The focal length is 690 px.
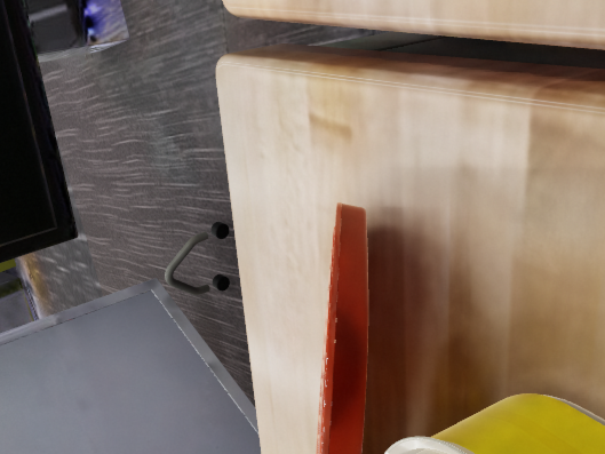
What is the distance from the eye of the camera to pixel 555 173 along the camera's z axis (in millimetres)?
200

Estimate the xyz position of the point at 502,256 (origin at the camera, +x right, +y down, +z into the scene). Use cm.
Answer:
(6.5, 1.0, 22.5)

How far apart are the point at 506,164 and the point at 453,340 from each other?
7.5 centimetres

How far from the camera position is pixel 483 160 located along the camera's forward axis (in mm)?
219

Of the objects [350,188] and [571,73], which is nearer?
[571,73]

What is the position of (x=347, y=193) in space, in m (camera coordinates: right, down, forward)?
(0.018, -0.013, 0.279)

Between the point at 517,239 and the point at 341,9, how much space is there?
4.10 inches

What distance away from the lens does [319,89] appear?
0.274m

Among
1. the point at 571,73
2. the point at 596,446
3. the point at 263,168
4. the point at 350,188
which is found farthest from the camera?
the point at 263,168

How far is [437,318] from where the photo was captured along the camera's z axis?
25.8 cm

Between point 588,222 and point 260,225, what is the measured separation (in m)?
0.178

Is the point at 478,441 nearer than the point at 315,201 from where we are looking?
Yes

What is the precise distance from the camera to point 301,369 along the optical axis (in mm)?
352

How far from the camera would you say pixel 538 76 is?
0.216 metres

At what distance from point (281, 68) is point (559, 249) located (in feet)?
0.462

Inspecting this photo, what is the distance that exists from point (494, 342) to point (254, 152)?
14.6 cm

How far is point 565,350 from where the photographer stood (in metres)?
0.216

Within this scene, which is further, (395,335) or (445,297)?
(395,335)

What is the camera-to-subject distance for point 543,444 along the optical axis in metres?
0.188

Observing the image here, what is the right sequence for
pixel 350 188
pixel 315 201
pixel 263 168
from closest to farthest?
1. pixel 350 188
2. pixel 315 201
3. pixel 263 168

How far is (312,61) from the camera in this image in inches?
11.12

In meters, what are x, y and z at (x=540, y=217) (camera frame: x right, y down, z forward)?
(0.072, -0.003, 0.209)

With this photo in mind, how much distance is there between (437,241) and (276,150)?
9.7 centimetres
